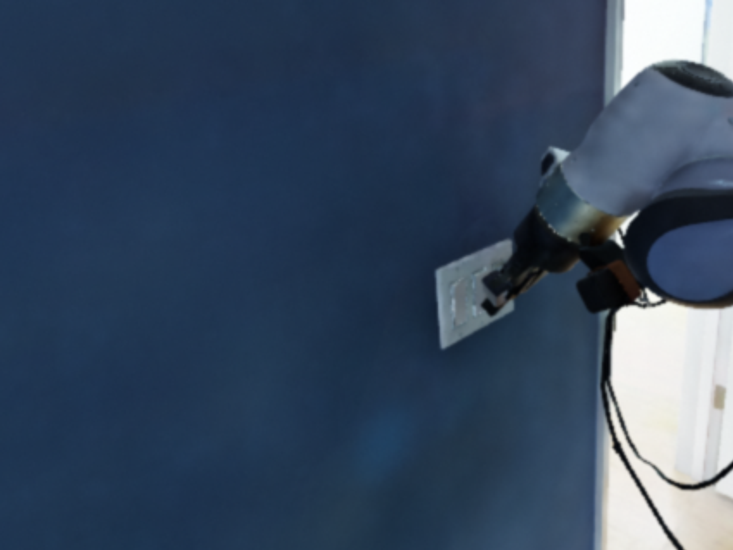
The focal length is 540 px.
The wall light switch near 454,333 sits 73.4 cm from the camera.
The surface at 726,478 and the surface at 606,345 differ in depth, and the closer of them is the surface at 606,345.
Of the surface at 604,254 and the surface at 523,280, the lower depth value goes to the surface at 604,254.
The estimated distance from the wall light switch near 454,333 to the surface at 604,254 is 24.4 cm.
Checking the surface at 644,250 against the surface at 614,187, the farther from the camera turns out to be the surface at 614,187.
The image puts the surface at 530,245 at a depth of 58.4 cm.
